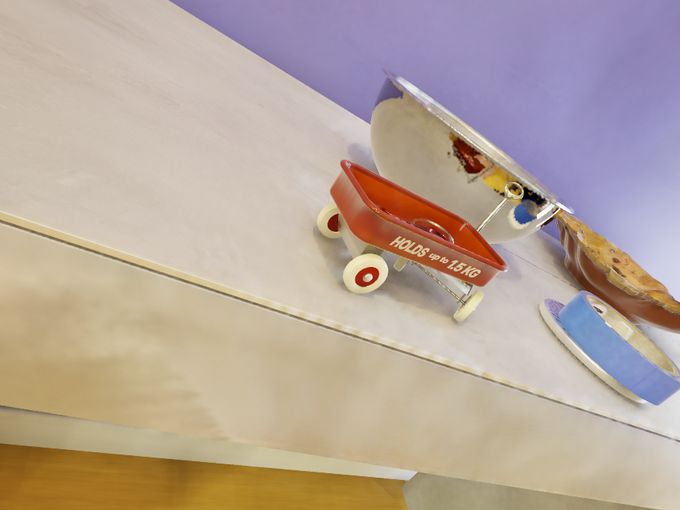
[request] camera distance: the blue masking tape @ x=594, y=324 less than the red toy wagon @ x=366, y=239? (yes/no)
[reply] no
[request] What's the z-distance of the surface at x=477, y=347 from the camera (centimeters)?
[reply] roughly 25.2 cm
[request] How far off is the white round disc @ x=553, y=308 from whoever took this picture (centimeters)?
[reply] roughly 38.2 cm
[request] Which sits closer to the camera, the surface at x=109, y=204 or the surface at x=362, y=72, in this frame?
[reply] the surface at x=109, y=204
